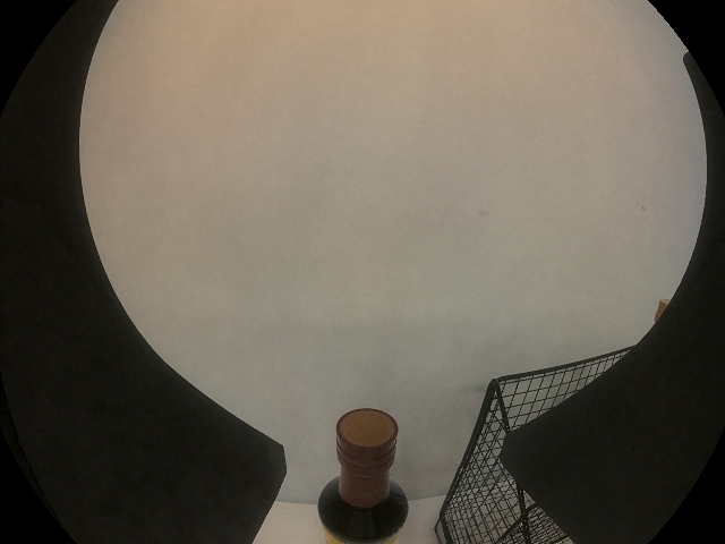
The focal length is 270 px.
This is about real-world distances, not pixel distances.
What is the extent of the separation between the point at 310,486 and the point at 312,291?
0.245m

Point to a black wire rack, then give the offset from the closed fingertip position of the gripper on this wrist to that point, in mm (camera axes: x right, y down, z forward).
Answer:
(479, 422), offset (78, 54, 100)

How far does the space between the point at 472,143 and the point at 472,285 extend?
11.4cm

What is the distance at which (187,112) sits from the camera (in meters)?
0.164

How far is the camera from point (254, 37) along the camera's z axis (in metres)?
0.154

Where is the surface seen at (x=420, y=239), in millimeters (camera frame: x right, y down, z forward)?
(43, -24, 198)

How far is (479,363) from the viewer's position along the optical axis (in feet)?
0.735

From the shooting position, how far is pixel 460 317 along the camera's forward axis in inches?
8.38

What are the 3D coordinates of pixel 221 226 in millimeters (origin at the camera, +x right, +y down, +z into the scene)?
(-107, -35, 186)

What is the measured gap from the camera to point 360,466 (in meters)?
0.109

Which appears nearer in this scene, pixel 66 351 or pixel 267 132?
pixel 66 351

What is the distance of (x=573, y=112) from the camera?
0.181 meters

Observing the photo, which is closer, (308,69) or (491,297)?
(308,69)

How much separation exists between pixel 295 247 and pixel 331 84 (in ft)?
0.420

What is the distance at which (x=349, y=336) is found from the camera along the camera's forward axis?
20.9 centimetres

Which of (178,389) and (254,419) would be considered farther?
(254,419)

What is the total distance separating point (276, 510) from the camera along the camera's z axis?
23.8 cm

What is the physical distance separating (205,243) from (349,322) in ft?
0.426
